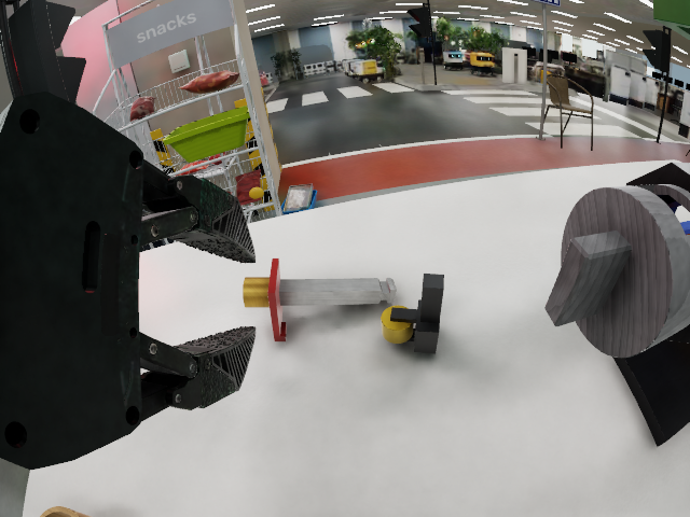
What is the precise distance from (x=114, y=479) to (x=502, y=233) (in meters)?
0.39

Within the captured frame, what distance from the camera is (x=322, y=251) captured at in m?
0.29

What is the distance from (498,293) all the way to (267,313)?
184 millimetres

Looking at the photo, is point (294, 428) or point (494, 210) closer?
point (294, 428)

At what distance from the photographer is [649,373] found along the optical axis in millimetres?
122

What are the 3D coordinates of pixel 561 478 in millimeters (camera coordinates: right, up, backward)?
(117, -120, -106)

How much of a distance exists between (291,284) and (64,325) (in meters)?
0.17

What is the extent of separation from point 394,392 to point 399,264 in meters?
0.12

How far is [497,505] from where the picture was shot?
0.351ft

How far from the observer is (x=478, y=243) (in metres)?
0.27

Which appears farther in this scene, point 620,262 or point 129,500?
point 129,500

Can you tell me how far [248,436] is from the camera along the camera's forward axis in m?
0.16

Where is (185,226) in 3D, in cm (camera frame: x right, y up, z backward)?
(-6.4, 1.3, -11.2)

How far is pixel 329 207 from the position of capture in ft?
1.18

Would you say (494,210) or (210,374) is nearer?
(210,374)

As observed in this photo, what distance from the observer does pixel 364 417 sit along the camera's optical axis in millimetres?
162

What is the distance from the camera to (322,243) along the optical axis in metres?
0.30
